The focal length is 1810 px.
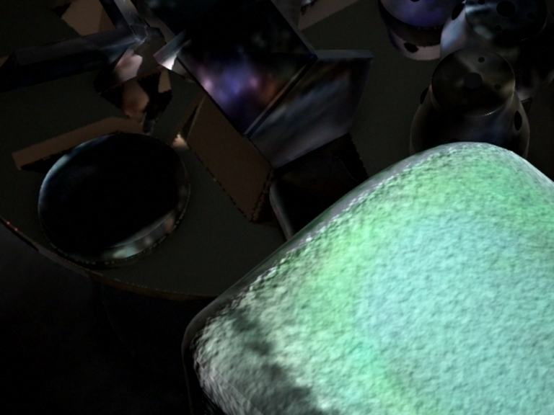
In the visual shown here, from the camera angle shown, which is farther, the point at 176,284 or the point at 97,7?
the point at 97,7

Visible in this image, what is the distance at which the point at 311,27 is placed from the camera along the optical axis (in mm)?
1285

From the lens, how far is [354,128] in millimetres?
1240

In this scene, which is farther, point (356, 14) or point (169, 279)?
point (356, 14)

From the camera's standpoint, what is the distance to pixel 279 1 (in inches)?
47.84

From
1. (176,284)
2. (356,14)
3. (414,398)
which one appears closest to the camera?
(414,398)

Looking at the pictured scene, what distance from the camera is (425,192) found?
70.0 centimetres

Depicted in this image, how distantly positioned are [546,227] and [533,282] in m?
0.04

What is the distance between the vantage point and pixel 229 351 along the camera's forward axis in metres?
0.66

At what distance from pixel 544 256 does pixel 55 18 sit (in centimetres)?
67.7

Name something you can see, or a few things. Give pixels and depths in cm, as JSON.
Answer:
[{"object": "black disc", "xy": [83, 199], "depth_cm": 119.8}, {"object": "dark angular bracket", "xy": [296, 94], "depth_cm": 115.9}]

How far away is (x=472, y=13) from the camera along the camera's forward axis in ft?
4.01

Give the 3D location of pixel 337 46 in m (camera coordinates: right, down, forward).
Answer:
(0.042, -0.114, 1.276)

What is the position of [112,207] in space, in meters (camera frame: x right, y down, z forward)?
(-0.108, 0.000, 1.195)

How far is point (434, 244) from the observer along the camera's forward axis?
2.238 feet

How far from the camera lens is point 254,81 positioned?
1165 millimetres

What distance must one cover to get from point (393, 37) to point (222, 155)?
0.15 m

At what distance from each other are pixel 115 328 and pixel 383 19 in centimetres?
41.5
